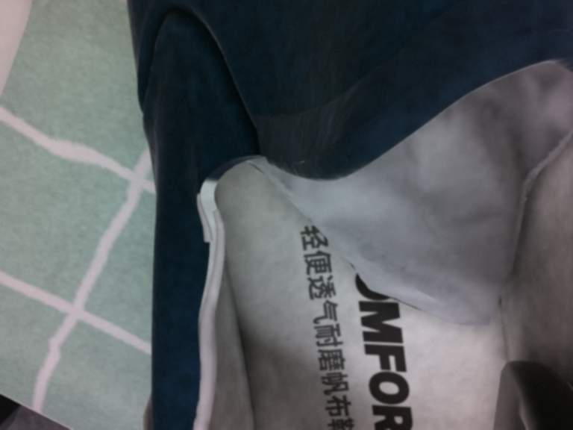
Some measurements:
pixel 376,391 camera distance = 13.6 centimeters
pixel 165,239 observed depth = 9.6 centimeters
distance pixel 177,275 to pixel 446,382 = 6.6 centimeters
